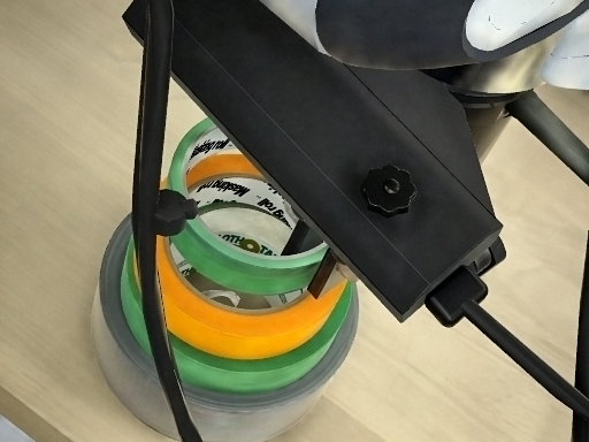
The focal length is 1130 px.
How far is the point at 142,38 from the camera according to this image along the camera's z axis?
0.35 meters

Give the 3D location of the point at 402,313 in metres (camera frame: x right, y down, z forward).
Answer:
(0.031, 0.027, 0.322)

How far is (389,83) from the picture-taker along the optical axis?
0.35m

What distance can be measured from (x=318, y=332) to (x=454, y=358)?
5.22 inches

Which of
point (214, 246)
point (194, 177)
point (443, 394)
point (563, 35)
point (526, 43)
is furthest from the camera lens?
point (443, 394)

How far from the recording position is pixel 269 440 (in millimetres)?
606

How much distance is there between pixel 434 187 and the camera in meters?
0.33

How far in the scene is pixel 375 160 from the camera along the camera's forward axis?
33.0cm

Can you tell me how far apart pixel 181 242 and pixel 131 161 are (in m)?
0.18

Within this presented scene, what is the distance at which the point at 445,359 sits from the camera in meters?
0.66

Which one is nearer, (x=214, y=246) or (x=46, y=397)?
(x=214, y=246)

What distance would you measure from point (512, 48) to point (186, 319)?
0.29 m

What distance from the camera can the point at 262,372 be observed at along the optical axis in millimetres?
543

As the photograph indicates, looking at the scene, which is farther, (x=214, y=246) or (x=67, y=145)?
(x=67, y=145)

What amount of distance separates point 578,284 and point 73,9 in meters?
0.37

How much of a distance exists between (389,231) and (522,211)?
43.3 centimetres

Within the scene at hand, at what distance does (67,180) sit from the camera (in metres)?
0.66

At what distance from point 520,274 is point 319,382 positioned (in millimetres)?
192

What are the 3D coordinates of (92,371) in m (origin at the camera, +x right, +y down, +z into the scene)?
(-0.108, 0.080, 0.602)

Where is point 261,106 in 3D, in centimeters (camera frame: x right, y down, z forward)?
(-1.0, -3.4, 33.5)

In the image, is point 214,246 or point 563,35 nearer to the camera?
point 563,35

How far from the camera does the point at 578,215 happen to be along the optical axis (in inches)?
29.41

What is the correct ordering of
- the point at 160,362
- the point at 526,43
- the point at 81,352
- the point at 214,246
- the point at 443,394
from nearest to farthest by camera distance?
the point at 526,43 < the point at 160,362 < the point at 214,246 < the point at 81,352 < the point at 443,394
